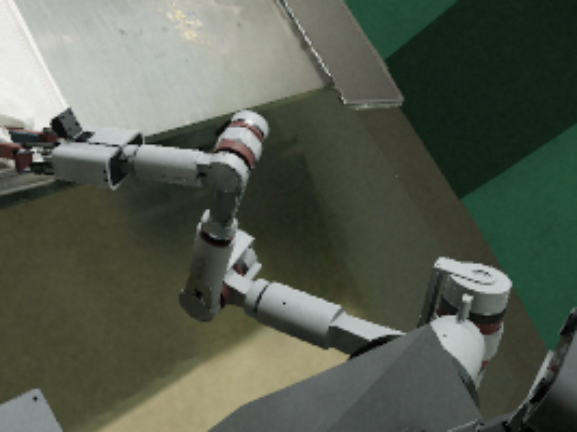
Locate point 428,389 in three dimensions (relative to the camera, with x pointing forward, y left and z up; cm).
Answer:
(61.3, -13.0, -15.6)

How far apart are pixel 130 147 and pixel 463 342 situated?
0.45m

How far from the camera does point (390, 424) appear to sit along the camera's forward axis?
0.55 meters

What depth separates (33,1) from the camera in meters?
1.14

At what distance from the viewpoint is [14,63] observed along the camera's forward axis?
3.145ft

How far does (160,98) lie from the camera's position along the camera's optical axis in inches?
49.79

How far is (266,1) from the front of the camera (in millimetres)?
1760

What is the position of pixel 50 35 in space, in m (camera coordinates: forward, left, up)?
(1.131, 0.409, 0.313)

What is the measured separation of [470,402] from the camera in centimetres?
65.4

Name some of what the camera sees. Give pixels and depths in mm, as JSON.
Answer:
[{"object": "white cloth", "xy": [3, 100], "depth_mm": 877}]

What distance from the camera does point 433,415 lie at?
0.60 m

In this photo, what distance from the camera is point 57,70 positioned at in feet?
3.62
